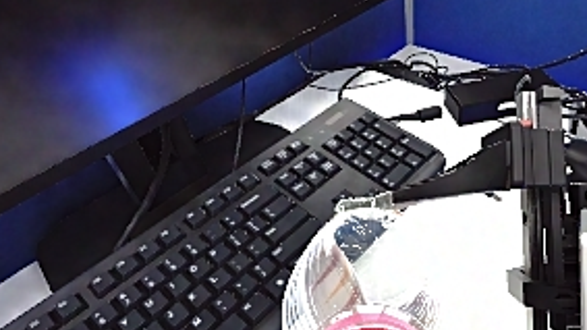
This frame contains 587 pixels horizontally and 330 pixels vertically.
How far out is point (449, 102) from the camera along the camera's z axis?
0.48 m

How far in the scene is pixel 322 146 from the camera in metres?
0.44

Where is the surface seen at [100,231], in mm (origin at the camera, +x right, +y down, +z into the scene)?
(-171, 64, 445)

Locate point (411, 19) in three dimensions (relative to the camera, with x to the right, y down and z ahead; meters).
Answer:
(0.226, -0.264, 0.735)

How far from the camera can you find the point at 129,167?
0.42 metres

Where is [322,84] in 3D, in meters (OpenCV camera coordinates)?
(0.053, -0.114, 0.599)

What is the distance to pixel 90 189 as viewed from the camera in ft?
1.58

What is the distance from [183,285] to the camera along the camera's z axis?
346mm

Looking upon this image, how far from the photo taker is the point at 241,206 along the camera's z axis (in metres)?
0.39

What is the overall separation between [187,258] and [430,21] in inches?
22.74

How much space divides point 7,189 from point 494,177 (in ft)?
0.90

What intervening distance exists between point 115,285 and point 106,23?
19.4 centimetres

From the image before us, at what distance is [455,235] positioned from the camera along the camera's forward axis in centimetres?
35.7

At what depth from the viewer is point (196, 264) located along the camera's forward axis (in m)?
0.36

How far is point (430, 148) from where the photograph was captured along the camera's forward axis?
0.42 metres
